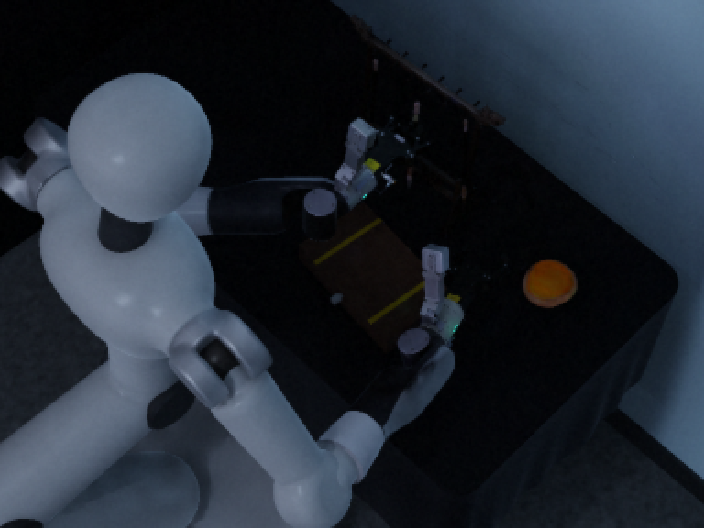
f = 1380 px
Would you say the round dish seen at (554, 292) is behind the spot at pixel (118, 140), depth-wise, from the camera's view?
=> Yes
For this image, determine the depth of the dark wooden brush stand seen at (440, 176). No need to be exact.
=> 262 cm
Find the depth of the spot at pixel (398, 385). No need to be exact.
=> 227 cm
